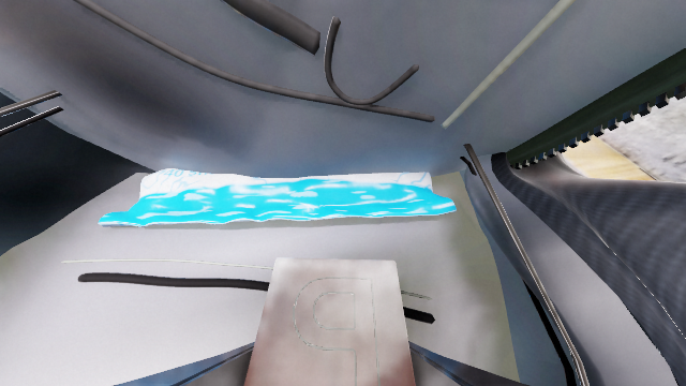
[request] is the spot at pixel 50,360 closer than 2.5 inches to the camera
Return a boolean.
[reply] False
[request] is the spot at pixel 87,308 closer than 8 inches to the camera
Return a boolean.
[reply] True
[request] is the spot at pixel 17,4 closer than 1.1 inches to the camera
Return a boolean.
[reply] False
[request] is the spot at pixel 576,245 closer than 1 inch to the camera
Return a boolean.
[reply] False
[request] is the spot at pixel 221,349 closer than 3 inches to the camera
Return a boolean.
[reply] False
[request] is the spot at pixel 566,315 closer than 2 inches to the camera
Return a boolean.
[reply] False
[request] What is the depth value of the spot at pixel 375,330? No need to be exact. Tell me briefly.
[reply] 3 inches or so.
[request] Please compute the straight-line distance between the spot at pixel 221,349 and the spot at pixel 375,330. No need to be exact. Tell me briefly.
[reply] It comes to 3 inches.
